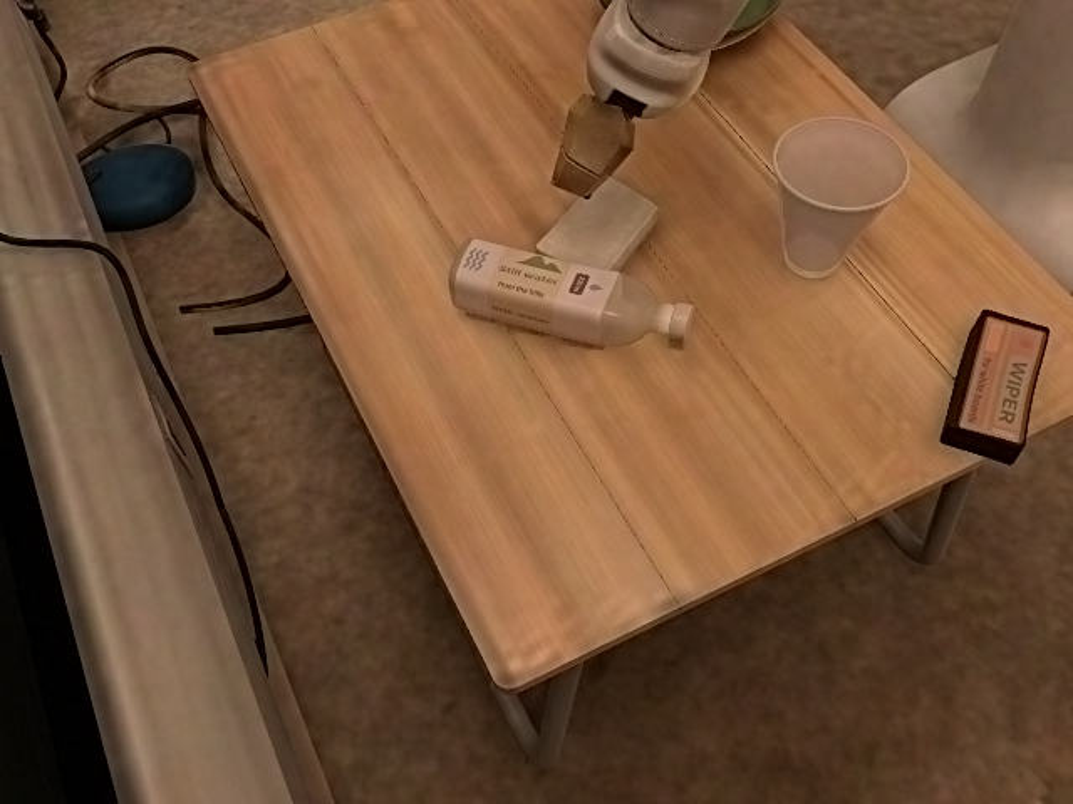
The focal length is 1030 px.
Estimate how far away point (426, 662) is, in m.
1.217
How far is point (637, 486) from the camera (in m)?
0.823
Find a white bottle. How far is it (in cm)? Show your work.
Position in the image: (513, 290)
Edge pixels: (449, 271), (669, 323)
Size in pixels = sqrt((669 - 449)^2 + (323 - 271)^2) = 226 px
Actual size ≈ 19.4 cm
Distance = focal length * actual size / size in pixels = 1030 * 19.4 / 226 = 88.4 cm
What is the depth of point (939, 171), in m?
1.010
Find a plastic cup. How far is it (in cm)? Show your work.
Position in the image: (862, 176)
Edge pixels: (781, 234), (875, 124)
Size in pixels = sqrt((875 - 781)^2 + (234 - 124)^2) = 145 px
Actual size ≈ 11.9 cm
Distance = focal length * actual size / size in pixels = 1030 * 11.9 / 145 = 84.5 cm
